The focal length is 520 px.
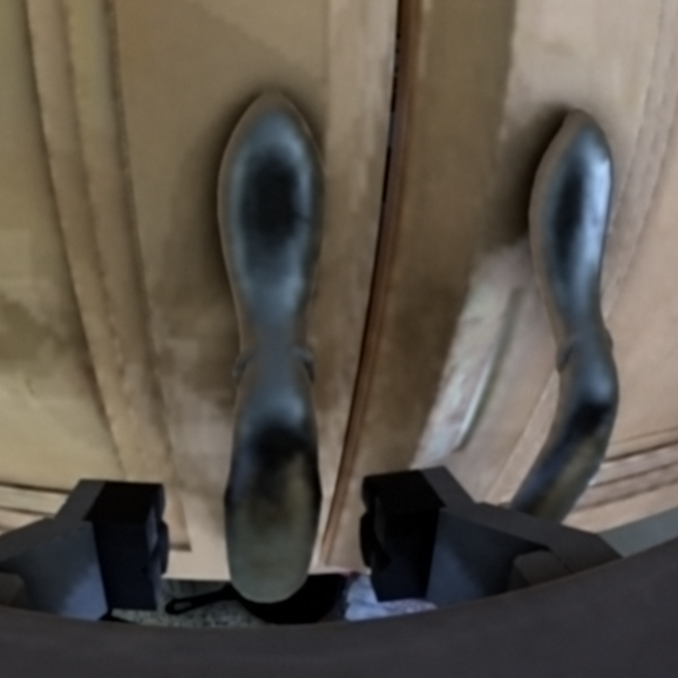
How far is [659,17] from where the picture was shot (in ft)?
0.22

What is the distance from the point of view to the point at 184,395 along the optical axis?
99mm

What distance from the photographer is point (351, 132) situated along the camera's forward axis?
0.245ft

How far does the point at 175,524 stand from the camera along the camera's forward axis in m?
0.14

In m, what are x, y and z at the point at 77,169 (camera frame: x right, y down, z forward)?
(-0.041, -0.026, 0.072)

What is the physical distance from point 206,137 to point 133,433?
0.07 meters

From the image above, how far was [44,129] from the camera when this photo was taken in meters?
0.07

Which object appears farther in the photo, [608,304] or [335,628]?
[608,304]

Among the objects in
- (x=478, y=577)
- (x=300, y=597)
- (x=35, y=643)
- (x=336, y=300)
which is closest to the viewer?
(x=35, y=643)

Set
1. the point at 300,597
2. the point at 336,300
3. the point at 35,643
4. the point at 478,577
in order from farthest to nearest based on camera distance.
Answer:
1. the point at 300,597
2. the point at 336,300
3. the point at 478,577
4. the point at 35,643

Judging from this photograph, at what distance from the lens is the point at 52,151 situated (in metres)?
0.07

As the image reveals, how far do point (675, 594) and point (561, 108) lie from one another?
0.07 m

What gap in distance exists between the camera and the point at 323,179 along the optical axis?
2.60 inches

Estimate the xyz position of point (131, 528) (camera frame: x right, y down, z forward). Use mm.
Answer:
(-29, 29, 70)

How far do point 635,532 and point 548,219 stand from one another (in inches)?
22.65

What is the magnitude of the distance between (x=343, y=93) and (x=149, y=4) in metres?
0.03

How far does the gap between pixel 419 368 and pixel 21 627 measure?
0.09 m

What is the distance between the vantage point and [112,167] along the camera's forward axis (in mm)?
70

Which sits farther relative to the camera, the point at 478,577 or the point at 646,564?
the point at 478,577

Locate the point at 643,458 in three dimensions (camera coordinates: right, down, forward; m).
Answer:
(0.110, 0.046, 0.165)

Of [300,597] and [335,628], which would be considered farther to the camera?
[300,597]

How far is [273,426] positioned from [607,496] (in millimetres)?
155

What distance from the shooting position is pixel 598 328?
0.242 feet
